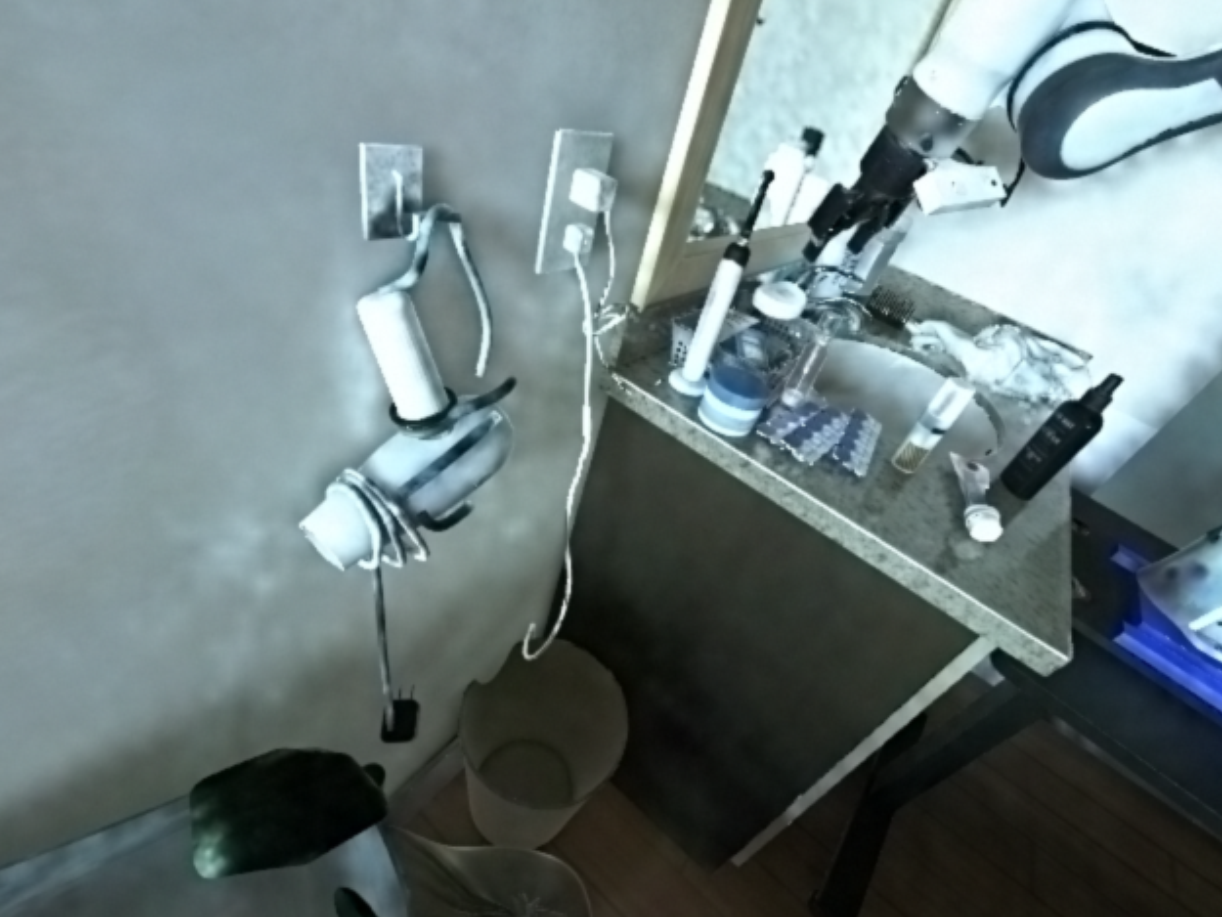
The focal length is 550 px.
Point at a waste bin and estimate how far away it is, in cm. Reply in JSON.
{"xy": [524, 720], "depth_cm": 113.3}
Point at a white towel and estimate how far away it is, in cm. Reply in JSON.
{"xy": [1045, 360], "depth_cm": 105.6}
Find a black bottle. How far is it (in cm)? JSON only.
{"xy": [1060, 429], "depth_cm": 66.2}
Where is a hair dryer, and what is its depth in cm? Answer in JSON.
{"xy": [423, 485], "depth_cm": 41.8}
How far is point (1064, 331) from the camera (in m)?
1.120
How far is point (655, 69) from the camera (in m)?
0.474
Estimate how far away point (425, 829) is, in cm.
100.9
